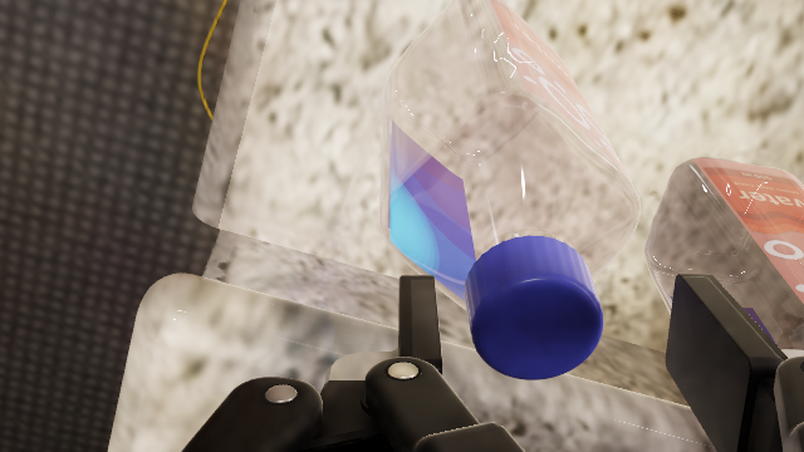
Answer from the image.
- Estimate how much forward motion is left before the fingertips draw even with point <318, 83>. Answer in cm. No need to be exact. Spell it out.
- Eighteen centimetres.
- How much farther forward along the approach axis is point <798, 10> than the fingertips, in cm? No need to be exact. Spell it out.
- Seventeen centimetres.
- Tell me how much farther the gripper must advance to line up with point <285, 57>. Answer in cm. No need to be exact. Spell it out.
- Eighteen centimetres.
- Estimate the vertical offset, in the end effector's frame, from the end-effector axis to point <318, 83>. Answer in cm. No need to be exact. Spell it out.
- Two centimetres up.
